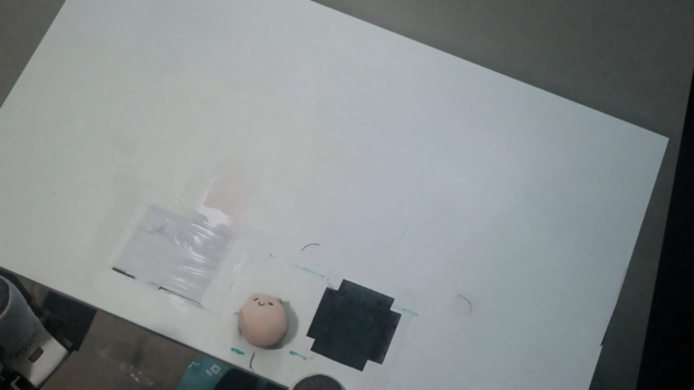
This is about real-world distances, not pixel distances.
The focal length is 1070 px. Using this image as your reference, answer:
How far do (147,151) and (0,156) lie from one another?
284mm

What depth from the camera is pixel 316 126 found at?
7.063 feet

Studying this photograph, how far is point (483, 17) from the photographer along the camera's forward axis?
3.146 m

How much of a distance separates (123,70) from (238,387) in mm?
874

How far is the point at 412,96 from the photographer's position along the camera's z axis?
7.194 feet

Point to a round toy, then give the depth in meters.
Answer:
(262, 321), 1.910 meters

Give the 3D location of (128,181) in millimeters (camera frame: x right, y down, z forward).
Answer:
(-427, -26, 2081)

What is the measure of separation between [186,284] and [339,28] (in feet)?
2.093

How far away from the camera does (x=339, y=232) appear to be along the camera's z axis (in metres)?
2.070

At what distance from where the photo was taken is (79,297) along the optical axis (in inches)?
78.23

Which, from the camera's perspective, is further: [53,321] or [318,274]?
[318,274]

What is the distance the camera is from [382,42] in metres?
2.237

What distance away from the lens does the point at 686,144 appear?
302.7cm

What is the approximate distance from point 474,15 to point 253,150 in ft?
4.098

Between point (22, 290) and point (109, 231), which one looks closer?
point (109, 231)

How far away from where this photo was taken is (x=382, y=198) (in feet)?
6.897

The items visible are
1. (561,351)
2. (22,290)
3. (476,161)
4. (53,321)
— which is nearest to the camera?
(53,321)

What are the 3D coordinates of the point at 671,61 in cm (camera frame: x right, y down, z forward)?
(95.3, -39.3, 313.2)
